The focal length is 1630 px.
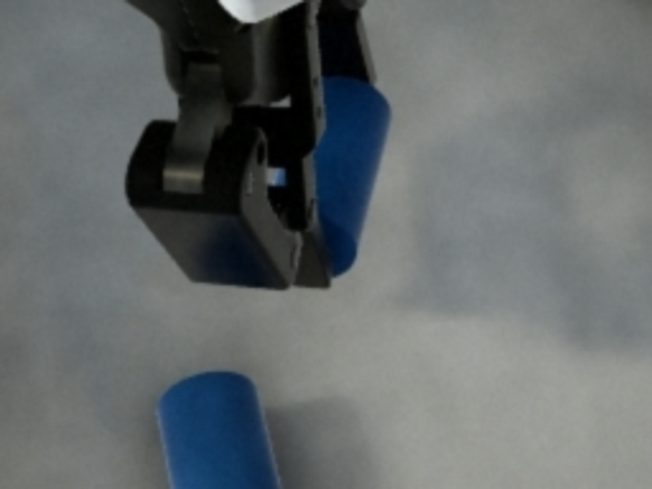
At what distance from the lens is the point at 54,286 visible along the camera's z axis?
19.68 inches

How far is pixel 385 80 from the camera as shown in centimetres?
55.1

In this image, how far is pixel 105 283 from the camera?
1.641 ft

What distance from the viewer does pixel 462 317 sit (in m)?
0.49

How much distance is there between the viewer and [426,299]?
1.624 feet

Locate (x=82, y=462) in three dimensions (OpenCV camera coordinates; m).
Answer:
(-0.069, 0.061, 0.462)

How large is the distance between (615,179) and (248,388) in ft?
0.49

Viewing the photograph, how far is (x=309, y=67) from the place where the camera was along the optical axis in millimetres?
391

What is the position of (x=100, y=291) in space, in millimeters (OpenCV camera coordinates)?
(-69, 14, 498)

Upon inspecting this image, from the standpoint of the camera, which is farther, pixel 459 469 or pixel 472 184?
pixel 472 184

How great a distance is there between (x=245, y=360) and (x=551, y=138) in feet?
0.43

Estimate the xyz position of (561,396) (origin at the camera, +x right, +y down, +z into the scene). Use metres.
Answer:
(0.068, 0.044, 0.473)

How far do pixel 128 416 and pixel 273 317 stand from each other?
54 millimetres

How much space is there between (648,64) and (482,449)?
16.4cm

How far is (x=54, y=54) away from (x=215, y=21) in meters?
0.22

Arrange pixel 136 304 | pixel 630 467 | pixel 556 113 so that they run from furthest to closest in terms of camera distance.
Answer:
1. pixel 556 113
2. pixel 136 304
3. pixel 630 467

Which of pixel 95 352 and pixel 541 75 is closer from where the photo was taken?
pixel 95 352

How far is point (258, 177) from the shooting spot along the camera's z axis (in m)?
0.37

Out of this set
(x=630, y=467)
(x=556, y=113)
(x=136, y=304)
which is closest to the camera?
(x=630, y=467)

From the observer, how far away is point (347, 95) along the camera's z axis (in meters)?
0.48

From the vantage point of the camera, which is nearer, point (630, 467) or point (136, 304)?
point (630, 467)

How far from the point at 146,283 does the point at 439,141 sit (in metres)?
0.11

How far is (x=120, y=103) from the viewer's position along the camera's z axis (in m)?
0.55
